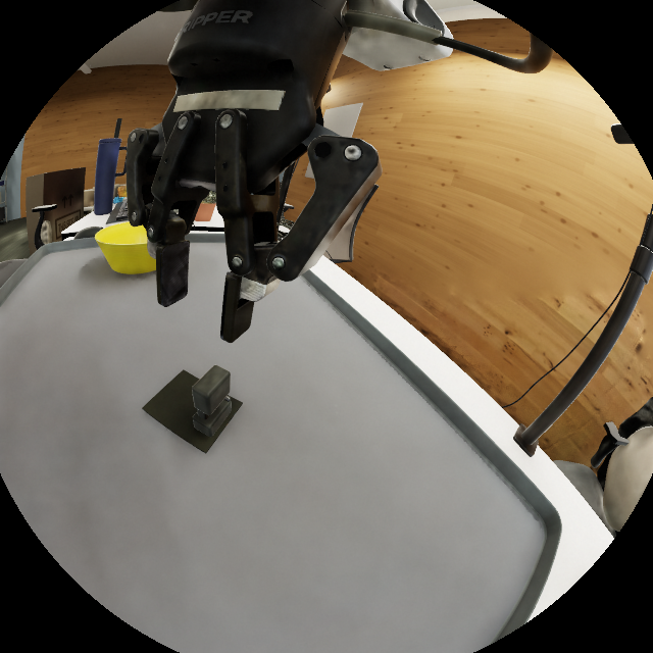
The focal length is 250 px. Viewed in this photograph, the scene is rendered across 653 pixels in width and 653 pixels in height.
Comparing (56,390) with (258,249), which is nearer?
(258,249)

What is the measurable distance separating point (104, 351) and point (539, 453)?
57.7 cm

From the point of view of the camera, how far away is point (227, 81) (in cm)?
5.8

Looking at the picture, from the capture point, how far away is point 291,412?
215 millimetres

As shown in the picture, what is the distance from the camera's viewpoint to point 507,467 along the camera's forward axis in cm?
19.2

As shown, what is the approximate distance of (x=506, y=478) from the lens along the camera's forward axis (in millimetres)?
190

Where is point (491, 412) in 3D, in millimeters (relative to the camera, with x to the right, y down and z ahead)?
(243, 127, 292)

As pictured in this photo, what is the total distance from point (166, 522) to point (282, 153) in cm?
21.1

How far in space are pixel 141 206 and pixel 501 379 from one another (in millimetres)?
1900

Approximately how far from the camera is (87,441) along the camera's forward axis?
113 mm

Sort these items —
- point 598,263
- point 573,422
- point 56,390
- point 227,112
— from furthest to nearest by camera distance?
point 573,422 > point 598,263 > point 56,390 > point 227,112

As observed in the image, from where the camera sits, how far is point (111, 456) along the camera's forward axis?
116 mm

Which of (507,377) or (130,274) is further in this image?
(507,377)

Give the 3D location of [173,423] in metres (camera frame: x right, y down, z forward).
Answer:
(-0.123, 0.079, 0.162)

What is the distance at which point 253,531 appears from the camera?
118 mm

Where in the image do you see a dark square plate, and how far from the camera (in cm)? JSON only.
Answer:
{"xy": [181, 408], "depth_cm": 17.6}

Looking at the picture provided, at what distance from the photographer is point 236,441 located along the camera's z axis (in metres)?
0.173

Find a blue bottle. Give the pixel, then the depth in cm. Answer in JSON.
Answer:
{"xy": [102, 183], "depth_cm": 47.5}

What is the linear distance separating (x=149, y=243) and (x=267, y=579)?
0.212m
